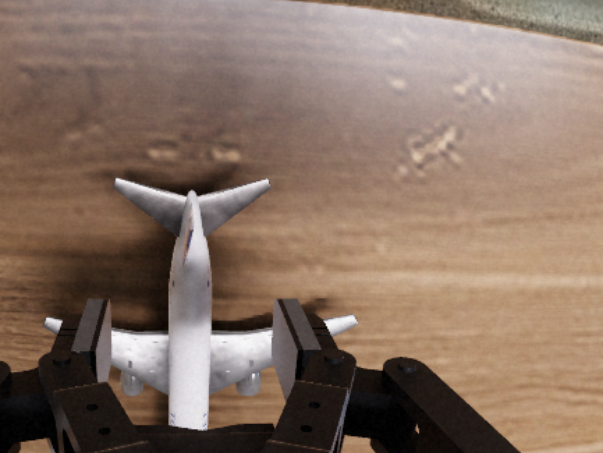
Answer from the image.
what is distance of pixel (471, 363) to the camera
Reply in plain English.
The estimated depth of pixel (471, 363) from the camera is 29.4 cm.
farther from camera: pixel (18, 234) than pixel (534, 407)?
no
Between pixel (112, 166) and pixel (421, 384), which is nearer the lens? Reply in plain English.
Looking at pixel (421, 384) and pixel (112, 166), the camera sits closer to pixel (421, 384).
